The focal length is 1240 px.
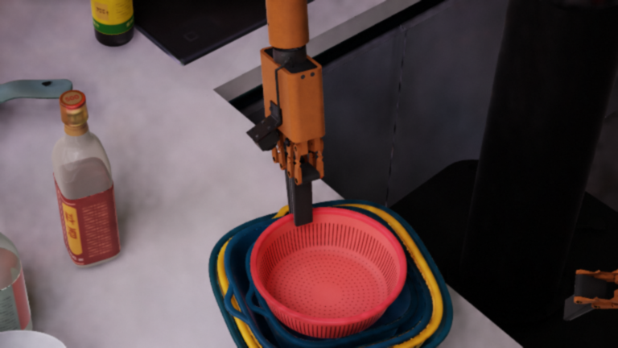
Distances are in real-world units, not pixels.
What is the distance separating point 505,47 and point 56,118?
626mm

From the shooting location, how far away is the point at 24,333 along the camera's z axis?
1.304 meters

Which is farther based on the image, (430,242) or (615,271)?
(430,242)

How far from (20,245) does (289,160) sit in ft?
1.322

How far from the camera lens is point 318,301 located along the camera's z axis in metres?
1.408

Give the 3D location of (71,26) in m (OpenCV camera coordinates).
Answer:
(-0.360, -0.223, 1.882)

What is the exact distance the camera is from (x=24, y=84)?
5.300 feet

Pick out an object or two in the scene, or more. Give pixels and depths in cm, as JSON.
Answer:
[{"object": "square glass bottle", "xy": [93, 195], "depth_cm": 145.7}, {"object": "light blue water scoop", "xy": [33, 85], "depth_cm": 161.8}, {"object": "red round colander", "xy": [342, 246], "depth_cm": 146.0}, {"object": "yellow colander basket", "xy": [423, 267], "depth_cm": 142.0}]

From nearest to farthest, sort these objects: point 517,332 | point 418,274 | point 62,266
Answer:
point 418,274, point 62,266, point 517,332

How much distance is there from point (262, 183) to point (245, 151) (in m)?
0.065

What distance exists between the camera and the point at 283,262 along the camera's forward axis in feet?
4.738

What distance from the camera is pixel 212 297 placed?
1517mm

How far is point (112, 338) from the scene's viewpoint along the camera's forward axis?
4.814 feet

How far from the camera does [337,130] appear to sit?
206.7 centimetres

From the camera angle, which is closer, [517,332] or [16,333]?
[16,333]

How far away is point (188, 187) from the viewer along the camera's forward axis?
1649 millimetres

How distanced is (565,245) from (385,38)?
0.456m

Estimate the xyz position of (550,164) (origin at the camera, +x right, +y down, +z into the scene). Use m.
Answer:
(0.323, -0.012, 1.668)
